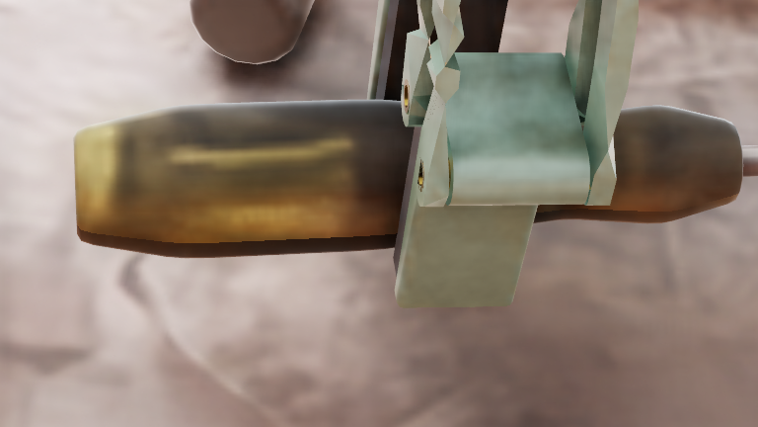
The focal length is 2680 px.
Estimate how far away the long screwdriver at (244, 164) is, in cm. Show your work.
Real size ≈ 2.9 cm
Endpoints: (242, 102), (247, 255)
Size in the image = √((247 − 242)² + (255 − 102)²) = 153 px
Depth = focal length × real size / size in the image = 2680 × 2.9 / 153 = 50.8 cm
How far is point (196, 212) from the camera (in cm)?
50.6
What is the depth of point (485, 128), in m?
0.46
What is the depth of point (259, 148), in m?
0.51
